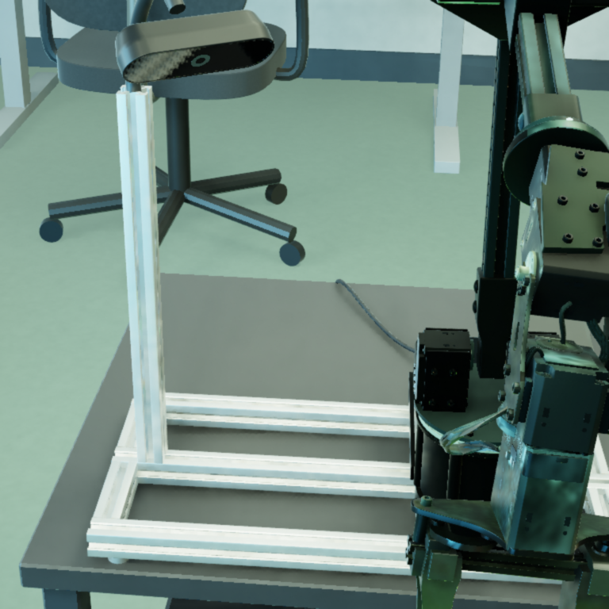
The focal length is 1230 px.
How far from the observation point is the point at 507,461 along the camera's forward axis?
52.2 centimetres

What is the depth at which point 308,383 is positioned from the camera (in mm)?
1085

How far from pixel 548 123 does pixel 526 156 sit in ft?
0.060

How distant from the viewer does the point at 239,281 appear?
1259 millimetres

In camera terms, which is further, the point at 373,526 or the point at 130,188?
the point at 373,526

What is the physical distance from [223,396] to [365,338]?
0.624ft

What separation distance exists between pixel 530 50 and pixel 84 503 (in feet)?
1.646

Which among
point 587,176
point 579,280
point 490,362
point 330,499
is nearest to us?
point 579,280

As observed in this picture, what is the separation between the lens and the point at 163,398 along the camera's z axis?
91.9 centimetres

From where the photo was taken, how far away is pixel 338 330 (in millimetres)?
1172

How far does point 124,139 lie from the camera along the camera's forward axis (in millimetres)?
811

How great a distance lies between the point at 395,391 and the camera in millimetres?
1075

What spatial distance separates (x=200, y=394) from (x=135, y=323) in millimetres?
162

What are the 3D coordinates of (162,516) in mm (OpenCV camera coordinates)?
(-105, 158, 914)

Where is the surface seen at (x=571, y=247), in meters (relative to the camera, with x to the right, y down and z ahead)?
(0.108, -0.023, 0.498)

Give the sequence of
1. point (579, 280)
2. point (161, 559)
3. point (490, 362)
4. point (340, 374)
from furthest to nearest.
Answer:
1. point (340, 374)
2. point (161, 559)
3. point (490, 362)
4. point (579, 280)

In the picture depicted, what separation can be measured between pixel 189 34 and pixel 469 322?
0.576 metres

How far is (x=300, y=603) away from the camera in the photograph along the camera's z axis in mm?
856

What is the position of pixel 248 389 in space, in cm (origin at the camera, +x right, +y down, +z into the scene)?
(-4.9, 7.5, 107.4)

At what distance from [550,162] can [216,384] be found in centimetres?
59.2

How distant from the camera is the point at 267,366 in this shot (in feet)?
3.639

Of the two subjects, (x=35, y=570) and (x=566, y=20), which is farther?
(x=35, y=570)

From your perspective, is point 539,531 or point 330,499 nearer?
point 539,531
